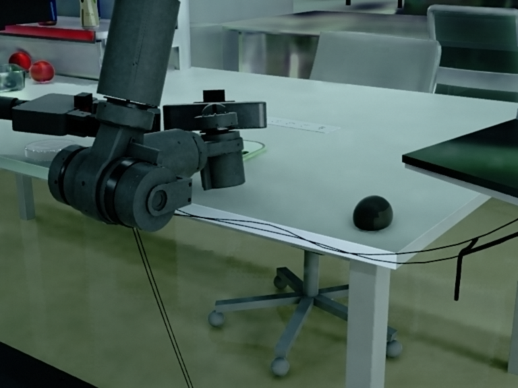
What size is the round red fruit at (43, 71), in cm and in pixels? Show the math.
Real size: about 7.6 cm
Opposite edges: (29, 71), (54, 71)
Apparent size = 54 - 29 = 25 px
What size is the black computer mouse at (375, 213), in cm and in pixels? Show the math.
Real size: about 6.2 cm
Opposite edges: (352, 213), (393, 213)
Apparent size = 393 - 352 = 41 px
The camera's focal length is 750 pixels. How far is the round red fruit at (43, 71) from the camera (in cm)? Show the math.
Depth = focal length * real size / apparent size = 750 * 7.6 / 25 = 228.0 cm
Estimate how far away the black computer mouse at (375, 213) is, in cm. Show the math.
Depth = focal length * real size / apparent size = 750 * 6.2 / 41 = 113.4 cm
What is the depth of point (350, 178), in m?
1.392
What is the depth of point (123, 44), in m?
0.820
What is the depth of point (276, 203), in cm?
125.9
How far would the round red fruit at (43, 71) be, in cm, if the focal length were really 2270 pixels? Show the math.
Depth = focal length * real size / apparent size = 2270 * 7.6 / 25 = 690.1 cm
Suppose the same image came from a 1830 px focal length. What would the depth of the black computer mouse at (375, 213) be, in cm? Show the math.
Depth = focal length * real size / apparent size = 1830 * 6.2 / 41 = 276.7 cm
